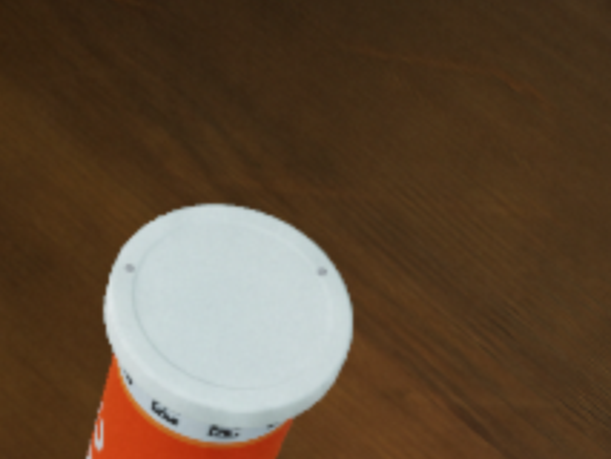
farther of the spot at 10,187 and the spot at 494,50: the spot at 494,50
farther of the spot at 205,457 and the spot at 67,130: the spot at 67,130
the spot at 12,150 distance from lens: 0.409 metres
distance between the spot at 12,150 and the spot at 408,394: 0.113 metres
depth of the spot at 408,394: 0.394 metres
